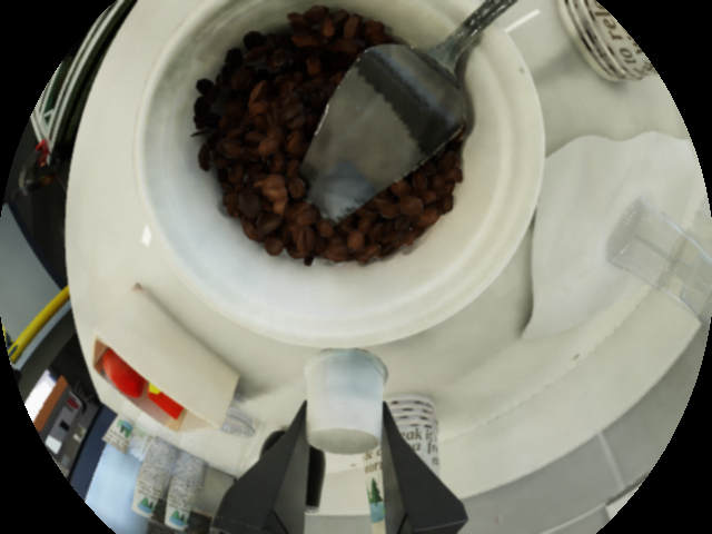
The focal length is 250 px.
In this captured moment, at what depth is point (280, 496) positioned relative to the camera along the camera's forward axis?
0.204 feet

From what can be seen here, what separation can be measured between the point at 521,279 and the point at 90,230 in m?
0.37

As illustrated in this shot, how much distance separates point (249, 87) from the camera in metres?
0.08

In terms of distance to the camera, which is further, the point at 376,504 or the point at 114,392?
the point at 114,392

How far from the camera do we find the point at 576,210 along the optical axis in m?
0.12

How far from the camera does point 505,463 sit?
0.737 feet

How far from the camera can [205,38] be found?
48mm

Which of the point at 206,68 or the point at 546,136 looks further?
the point at 546,136

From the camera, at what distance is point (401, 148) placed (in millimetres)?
87

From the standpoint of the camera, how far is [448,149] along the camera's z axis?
0.09 m

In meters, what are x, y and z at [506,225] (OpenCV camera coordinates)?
(0.056, -0.015, 0.079)

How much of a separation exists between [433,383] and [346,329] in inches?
6.50

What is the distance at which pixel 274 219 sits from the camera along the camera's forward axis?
0.10 metres

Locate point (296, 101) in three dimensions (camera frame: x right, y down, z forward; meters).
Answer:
(-0.024, -0.065, 0.081)

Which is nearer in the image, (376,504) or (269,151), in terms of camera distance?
(269,151)

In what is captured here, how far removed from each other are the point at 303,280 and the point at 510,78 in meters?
0.12

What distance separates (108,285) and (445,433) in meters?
0.47
